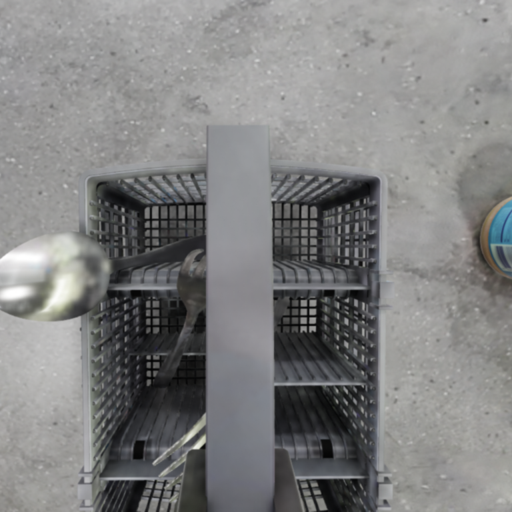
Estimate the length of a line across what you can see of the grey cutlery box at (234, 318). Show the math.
True span ≈ 15.1 cm
Endpoints: (80, 317), (385, 319)
Span in the image = √((385 − 80)² + (319 − 317)²) = 305 px
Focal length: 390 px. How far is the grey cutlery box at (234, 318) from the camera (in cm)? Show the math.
Depth = focal length × true span ÷ span in the image = 390 × 15.1 ÷ 305 = 19.3 cm
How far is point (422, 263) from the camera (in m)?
0.34
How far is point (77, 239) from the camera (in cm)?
17.6
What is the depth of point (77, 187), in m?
0.33
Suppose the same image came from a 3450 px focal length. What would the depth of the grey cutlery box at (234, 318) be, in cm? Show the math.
Depth = focal length × true span ÷ span in the image = 3450 × 15.1 ÷ 305 = 170.8 cm
